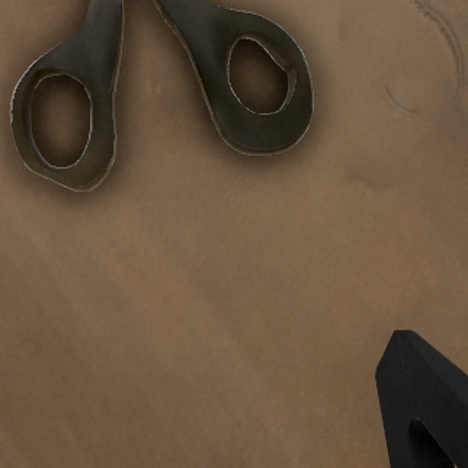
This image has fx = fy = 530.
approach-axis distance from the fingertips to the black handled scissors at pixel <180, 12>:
0.104 m.
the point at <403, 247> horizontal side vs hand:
Right.
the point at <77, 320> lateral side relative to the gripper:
Left.
